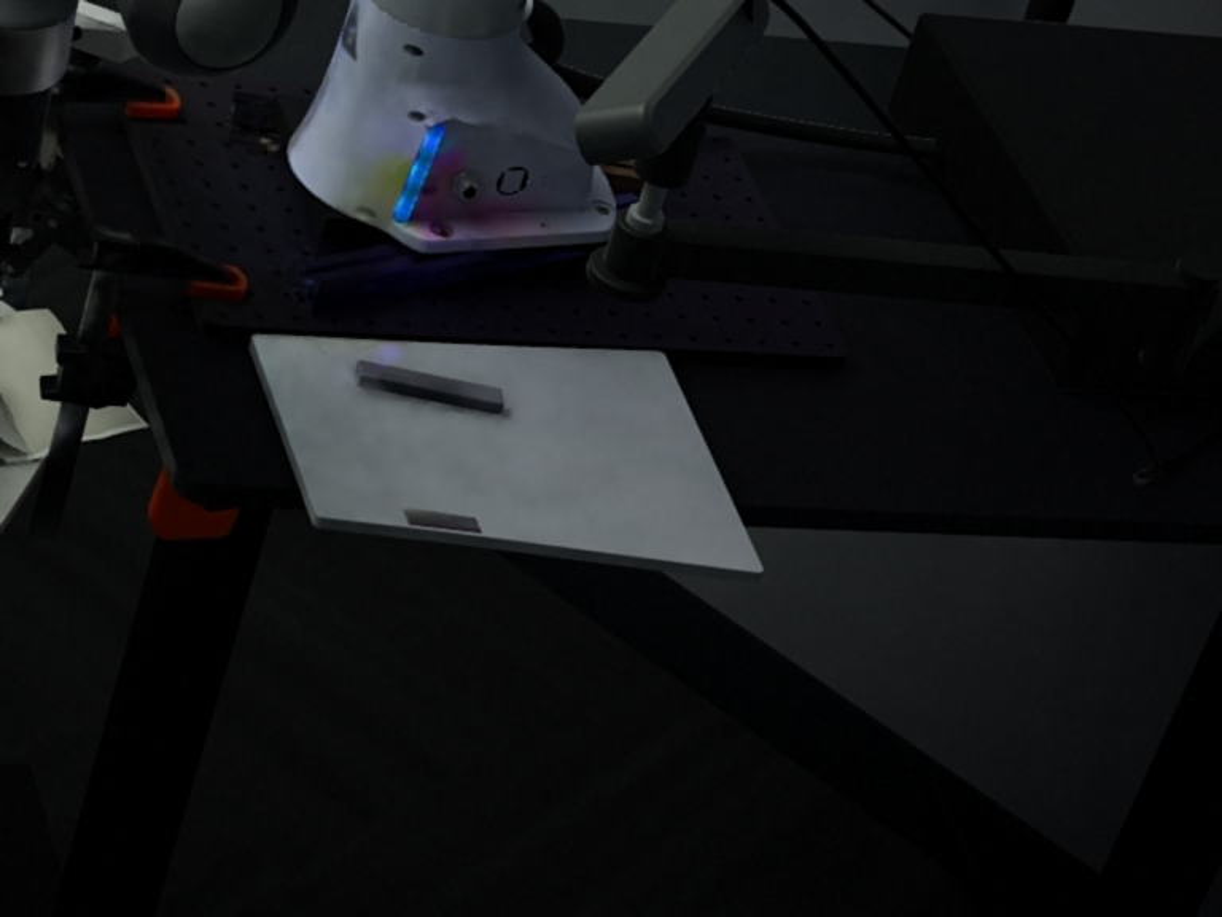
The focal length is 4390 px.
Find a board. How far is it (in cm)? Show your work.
Pixel: (379, 443)
Opposite edges: (272, 412), (717, 468)
Size in pixels = sqrt((717 - 272)^2 + (468 - 412)^2) = 449 px
Real size: about 29.3 cm
Distance = focal length * real size / size in pixels = 4390 * 29.3 / 449 = 286.5 cm
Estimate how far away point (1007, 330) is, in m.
3.08
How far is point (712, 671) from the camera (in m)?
4.07
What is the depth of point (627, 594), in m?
4.10
